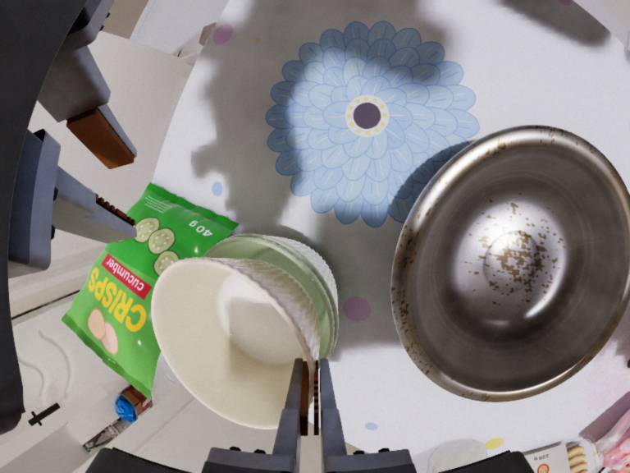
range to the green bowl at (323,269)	19.4 centimetres
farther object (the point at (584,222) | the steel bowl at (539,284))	the steel bowl at (539,284)
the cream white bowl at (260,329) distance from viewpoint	18.9 centimetres
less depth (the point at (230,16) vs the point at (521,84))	the point at (521,84)
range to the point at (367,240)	21.8 centimetres
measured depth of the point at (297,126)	21.7 centimetres
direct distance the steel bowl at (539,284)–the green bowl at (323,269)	17.5 centimetres
